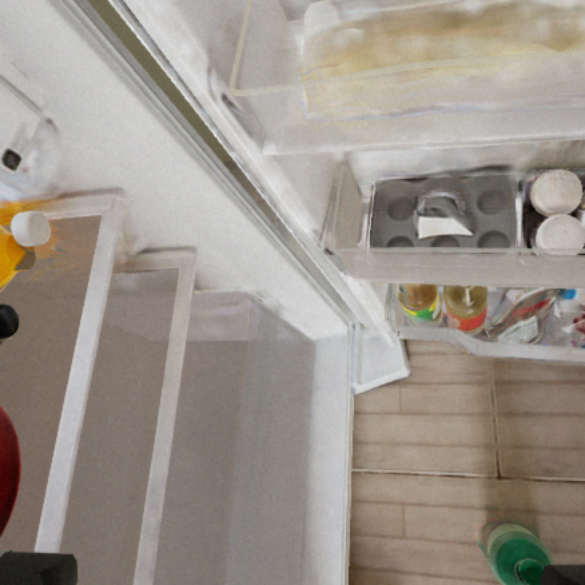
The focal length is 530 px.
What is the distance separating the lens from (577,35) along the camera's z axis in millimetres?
288

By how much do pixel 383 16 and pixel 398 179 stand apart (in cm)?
30.0

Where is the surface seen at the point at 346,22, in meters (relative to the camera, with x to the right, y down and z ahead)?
(0.033, -0.166, 0.324)

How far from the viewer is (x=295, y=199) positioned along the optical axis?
45.9 cm

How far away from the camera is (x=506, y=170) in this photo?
1.894 ft

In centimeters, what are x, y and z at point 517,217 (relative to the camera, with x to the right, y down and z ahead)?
(23.7, -8.0, 55.9)

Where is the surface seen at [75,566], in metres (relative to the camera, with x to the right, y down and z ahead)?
(-0.034, 0.043, 0.083)

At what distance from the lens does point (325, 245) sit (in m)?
0.54

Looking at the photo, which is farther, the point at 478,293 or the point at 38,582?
the point at 478,293

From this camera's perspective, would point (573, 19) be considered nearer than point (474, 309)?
Yes

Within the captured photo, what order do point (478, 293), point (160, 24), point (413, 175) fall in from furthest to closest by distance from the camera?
point (478, 293), point (413, 175), point (160, 24)

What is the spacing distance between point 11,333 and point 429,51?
39.5 cm

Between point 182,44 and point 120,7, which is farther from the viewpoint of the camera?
point 120,7

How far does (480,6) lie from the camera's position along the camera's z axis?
11.84 inches

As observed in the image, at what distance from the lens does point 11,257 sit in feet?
1.53

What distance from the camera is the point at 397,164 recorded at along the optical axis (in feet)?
1.97

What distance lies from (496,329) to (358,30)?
0.68 metres

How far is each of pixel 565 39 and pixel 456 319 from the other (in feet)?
1.96

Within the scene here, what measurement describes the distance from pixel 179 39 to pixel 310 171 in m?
0.22

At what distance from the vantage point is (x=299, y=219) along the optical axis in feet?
1.60

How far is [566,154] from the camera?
0.53 m

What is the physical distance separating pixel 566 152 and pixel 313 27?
0.33 meters

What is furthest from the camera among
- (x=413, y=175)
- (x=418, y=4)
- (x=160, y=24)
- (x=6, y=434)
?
(x=413, y=175)
